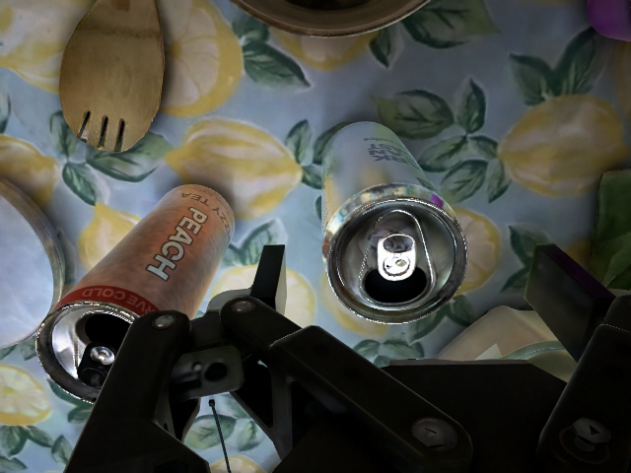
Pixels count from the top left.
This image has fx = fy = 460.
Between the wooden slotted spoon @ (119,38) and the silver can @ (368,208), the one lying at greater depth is the wooden slotted spoon.
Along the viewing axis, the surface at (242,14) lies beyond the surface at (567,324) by 14.3 centimetres.
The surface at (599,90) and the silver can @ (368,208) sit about 21.8 centimetres from each other.
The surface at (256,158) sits 31.3 centimetres from the camera.
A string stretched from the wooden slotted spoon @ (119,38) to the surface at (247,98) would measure 8.3 centimetres.
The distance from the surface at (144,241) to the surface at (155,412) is 15.9 centimetres.
